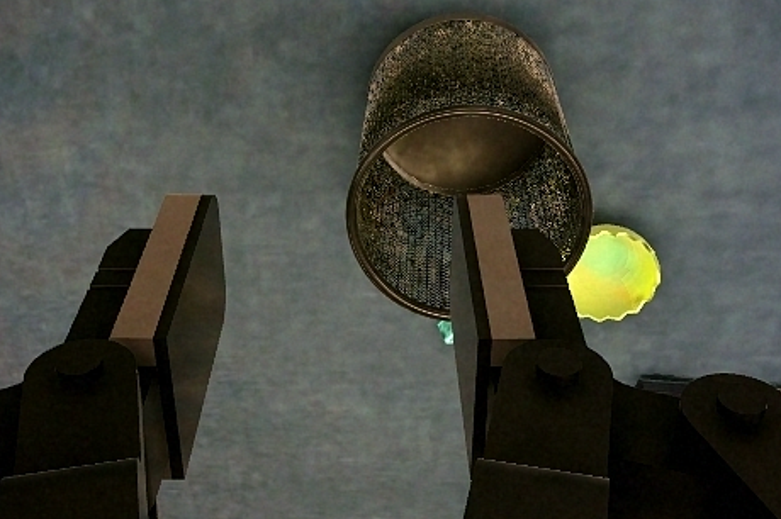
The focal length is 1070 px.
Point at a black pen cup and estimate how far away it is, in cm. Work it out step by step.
Location: (498, 102)
Edge pixels: (346, 201), (566, 127)
Apparent size = sqrt((566 - 346)^2 + (201 - 127)^2) = 232 px
True size ≈ 8.4 cm
Distance from the camera = focal length * true size / apparent size = 1070 * 8.4 / 232 = 38.7 cm
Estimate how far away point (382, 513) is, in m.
0.594
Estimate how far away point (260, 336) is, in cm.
53.2
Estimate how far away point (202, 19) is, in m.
0.448
